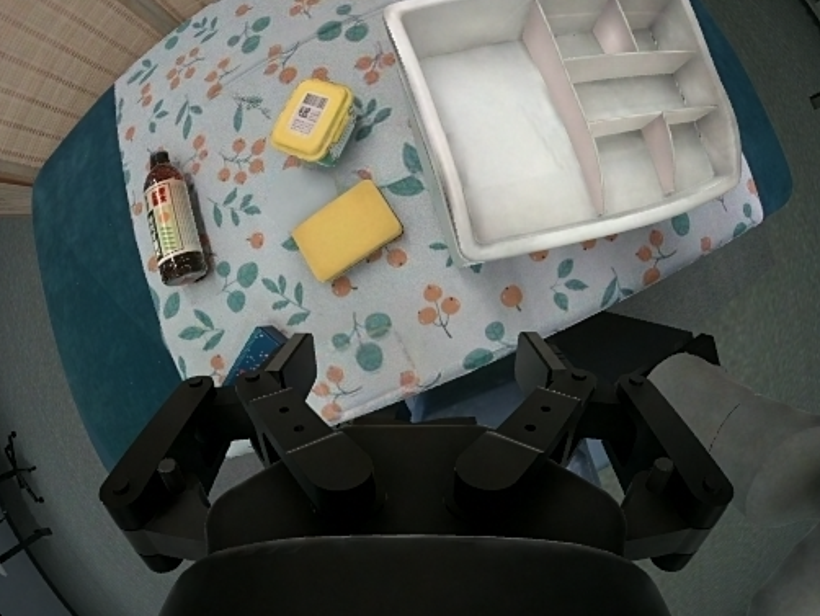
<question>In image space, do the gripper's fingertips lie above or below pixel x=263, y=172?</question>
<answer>Below.</answer>
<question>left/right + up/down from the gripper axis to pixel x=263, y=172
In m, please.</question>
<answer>Left 0.197 m; up 0.102 m.</answer>
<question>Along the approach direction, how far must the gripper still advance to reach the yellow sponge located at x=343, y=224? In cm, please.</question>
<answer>25.0 cm.</answer>
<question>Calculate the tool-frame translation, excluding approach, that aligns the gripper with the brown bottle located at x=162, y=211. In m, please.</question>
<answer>Left 0.321 m; up 0.066 m.</answer>
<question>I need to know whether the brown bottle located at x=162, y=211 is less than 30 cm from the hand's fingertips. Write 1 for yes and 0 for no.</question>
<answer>0</answer>
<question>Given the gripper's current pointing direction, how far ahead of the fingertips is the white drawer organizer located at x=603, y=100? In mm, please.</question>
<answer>88 mm.</answer>
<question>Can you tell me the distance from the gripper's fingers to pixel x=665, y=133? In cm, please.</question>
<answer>20.1 cm.</answer>
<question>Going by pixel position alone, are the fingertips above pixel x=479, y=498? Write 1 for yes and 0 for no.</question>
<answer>1.</answer>
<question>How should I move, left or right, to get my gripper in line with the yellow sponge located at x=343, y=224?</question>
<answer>Left.</answer>
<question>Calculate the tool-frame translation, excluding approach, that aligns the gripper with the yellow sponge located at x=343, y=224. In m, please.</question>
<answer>Left 0.079 m; up 0.033 m.</answer>
